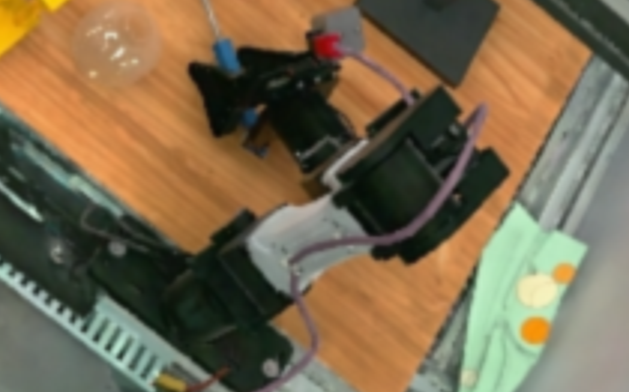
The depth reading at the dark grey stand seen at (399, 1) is 2.78 meters.
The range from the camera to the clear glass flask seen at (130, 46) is 2.55 meters.
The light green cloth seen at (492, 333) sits 2.71 meters from the camera.
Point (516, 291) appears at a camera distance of 2.74 meters.
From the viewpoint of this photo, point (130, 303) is 2.52 meters away.
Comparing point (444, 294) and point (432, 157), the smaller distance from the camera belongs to point (432, 157).
